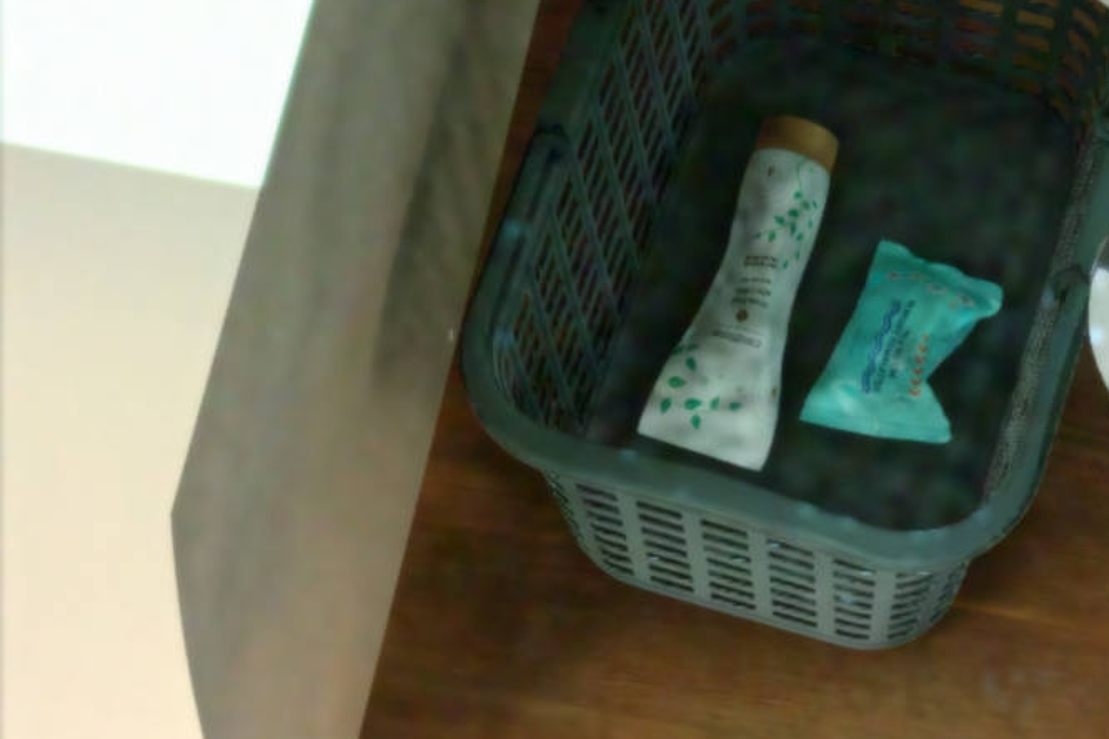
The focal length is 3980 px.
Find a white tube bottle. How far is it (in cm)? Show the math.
Location: (728, 355)
Edges: (699, 452), (809, 121)
Size in the image = sqrt((809 - 699)^2 + (452 - 121)^2) = 349 px
Real size ≈ 20.4 cm
Distance = focal length * real size / size in the image = 3980 * 20.4 / 349 = 232.6 cm
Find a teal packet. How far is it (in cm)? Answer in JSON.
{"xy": [896, 313], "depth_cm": 225.4}
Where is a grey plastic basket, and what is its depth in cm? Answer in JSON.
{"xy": [911, 127], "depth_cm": 235.3}
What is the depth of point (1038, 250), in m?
2.313
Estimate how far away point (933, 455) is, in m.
2.255
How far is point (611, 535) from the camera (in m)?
2.145
